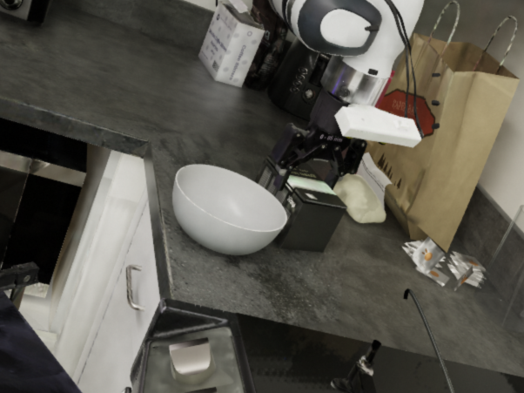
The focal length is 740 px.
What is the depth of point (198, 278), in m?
0.958
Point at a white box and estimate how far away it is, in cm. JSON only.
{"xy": [245, 35], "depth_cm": 164.1}
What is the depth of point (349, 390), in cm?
82.3
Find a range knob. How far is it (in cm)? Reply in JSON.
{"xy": [185, 370], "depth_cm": 79.9}
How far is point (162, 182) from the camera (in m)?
1.148
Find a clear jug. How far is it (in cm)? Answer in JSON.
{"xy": [510, 272], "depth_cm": 115.9}
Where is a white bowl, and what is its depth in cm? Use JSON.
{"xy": [248, 220], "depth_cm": 111.4}
